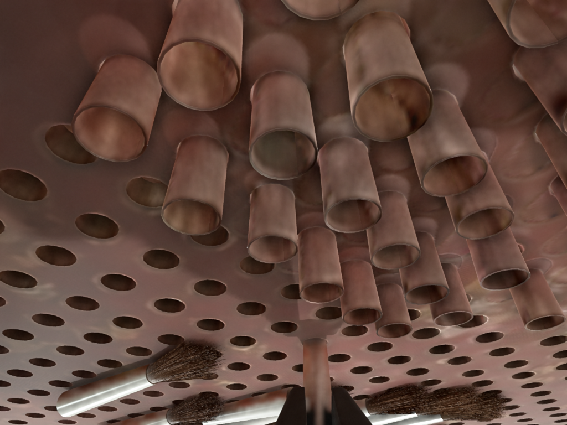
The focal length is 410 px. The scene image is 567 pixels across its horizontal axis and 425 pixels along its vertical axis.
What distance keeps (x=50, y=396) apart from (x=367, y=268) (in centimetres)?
13.1

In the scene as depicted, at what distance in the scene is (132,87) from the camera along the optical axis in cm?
4.4

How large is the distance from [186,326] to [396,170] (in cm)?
7.0

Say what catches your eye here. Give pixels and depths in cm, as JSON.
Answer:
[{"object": "small brush", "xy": [67, 400], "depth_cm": 13.3}]

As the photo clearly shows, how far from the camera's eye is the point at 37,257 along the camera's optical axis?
7.9 cm

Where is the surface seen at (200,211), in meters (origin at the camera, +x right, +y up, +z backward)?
(-0.012, 0.000, -0.057)

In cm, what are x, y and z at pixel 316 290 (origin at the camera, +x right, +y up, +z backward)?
(0.6, -1.4, -7.3)

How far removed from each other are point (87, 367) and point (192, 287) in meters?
0.062

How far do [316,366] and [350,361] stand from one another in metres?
0.022

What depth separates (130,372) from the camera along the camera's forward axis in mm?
123

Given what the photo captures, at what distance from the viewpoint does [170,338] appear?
4.50 inches

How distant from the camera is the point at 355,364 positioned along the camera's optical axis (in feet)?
0.420

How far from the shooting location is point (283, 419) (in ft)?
0.266

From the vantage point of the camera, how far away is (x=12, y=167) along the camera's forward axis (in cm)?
6.0

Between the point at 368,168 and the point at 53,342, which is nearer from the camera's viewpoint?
the point at 368,168

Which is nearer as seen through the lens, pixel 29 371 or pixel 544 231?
pixel 544 231

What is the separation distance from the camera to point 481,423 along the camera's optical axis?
0.192 m

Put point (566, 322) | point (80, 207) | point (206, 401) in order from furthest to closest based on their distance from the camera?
point (206, 401)
point (566, 322)
point (80, 207)
